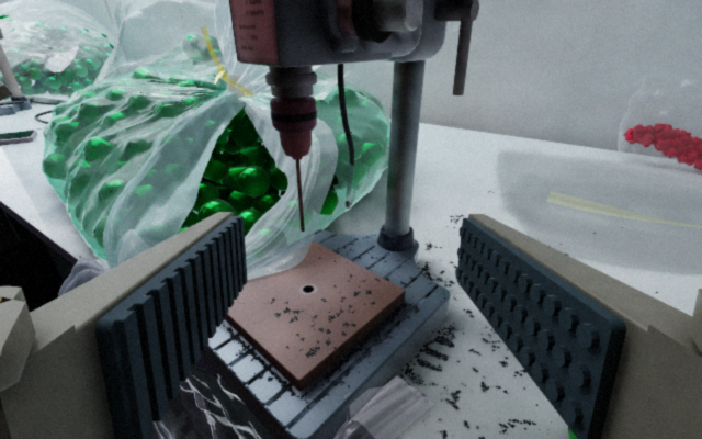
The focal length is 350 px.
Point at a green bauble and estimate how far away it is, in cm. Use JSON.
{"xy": [251, 182], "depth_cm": 41.0}
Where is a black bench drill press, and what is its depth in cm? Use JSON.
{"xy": [267, 43], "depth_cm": 17.1}
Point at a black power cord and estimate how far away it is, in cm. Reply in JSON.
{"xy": [341, 78], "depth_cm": 33.1}
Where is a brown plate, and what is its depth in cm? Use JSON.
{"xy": [297, 344], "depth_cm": 22.8}
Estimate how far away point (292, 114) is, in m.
0.197
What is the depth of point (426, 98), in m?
0.899
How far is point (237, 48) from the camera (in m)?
0.189
